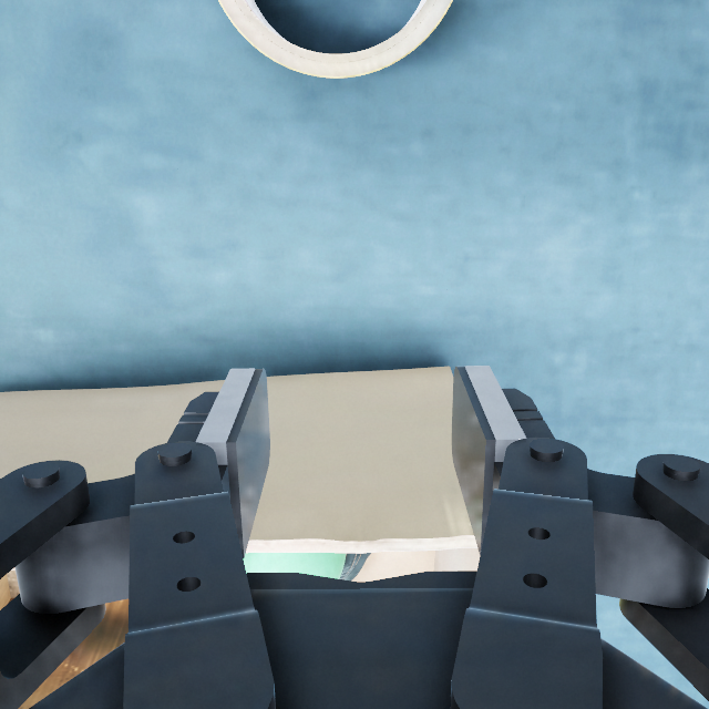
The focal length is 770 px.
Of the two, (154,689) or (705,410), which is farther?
(705,410)

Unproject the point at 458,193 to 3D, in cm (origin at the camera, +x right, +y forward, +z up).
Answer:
(4.6, 34.3, 7.2)

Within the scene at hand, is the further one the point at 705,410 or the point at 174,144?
the point at 705,410

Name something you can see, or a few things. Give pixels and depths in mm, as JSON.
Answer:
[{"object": "tape roll", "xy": [249, 13], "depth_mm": 270}]

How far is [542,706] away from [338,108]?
302 millimetres

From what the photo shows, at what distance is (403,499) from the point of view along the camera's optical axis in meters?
0.245

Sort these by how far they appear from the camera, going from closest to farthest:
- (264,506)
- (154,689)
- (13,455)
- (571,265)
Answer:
(154,689) → (264,506) → (13,455) → (571,265)

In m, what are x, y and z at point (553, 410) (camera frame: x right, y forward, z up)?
(0.097, 0.379, -0.027)

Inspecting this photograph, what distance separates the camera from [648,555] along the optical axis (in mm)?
111

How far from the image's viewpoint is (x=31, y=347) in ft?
1.202

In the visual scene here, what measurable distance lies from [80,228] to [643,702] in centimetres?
32.6

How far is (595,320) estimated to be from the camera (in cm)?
36.4

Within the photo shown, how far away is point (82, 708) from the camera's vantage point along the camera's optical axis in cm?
7.2

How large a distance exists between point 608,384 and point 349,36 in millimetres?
200

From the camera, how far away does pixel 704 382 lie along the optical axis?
37.5cm

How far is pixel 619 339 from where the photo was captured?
367 mm

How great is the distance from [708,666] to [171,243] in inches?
11.60

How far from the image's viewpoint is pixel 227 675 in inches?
2.54
